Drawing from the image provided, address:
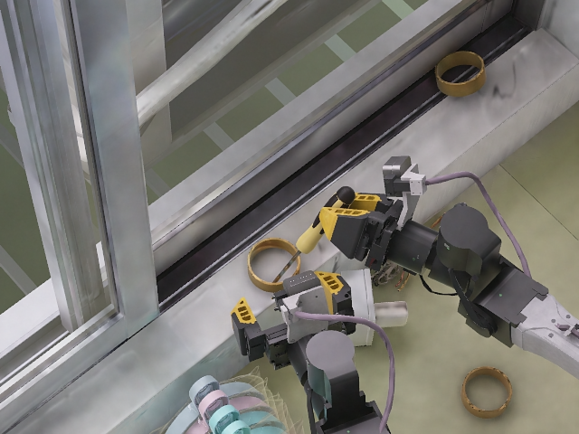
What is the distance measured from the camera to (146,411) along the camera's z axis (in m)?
2.094

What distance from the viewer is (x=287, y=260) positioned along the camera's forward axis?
7.113 feet

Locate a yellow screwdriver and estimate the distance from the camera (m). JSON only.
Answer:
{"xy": [312, 238], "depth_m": 2.079}

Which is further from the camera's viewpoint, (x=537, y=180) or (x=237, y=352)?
(x=537, y=180)

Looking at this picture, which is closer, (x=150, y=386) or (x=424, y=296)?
(x=150, y=386)

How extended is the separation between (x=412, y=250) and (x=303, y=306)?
14.8cm

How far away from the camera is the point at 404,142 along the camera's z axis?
2255mm

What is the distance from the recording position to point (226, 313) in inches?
83.90

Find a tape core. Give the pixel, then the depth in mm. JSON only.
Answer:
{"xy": [465, 399], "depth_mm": 2203}

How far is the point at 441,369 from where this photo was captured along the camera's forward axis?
2.246 m

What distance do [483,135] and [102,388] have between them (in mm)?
620

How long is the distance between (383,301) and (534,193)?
0.278 meters

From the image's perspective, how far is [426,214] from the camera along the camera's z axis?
232.4 centimetres

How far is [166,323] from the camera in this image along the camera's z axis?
212.3 cm

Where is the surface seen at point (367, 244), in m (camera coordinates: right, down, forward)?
(0.095, 0.034, 2.030)

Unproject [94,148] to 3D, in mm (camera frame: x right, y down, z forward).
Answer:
(-198, -69, 1694)

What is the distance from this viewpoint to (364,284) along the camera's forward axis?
7.249 feet

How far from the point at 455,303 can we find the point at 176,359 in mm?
421

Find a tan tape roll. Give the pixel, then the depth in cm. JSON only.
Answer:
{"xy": [453, 61], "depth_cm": 232.0}

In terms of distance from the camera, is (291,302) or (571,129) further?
(571,129)
